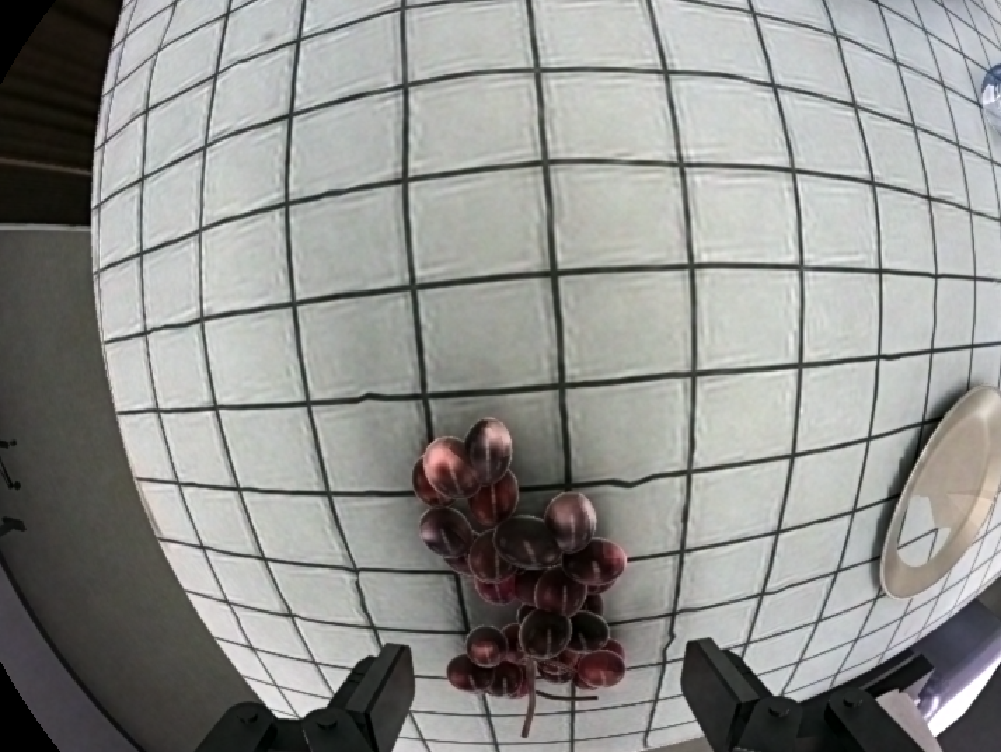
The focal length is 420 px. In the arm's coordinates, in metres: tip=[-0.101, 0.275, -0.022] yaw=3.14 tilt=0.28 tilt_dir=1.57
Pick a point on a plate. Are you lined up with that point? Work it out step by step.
Plate: at (972, 438)
Spot straight below the gripper: (548, 648)
Gap right in the picture: about 0.259 m
Gap up in the picture: about 0.044 m
Picture right, in the arm's axes = (cos(yaw), sin(yaw)) = (cos(3.14), sin(3.14)) = (-1.000, 0.002)
Picture up, in the arm's axes = (-sin(yaw), cos(yaw)) = (-0.002, -1.000)
Move = gap right * picture right + gap up * picture up = 0.259 * (-1.000, 0.002) + 0.044 * (-0.002, -1.000) = (-0.259, -0.043) m
New position = tip + move = (-0.101, 0.275) + (-0.259, -0.043) = (-0.360, 0.232) m
Distance to move = sqrt((-0.259)^2 + (-0.043)^2) = 0.263 m
Lined up (within 0.02 m)? 0.263 >= 0.02, so no
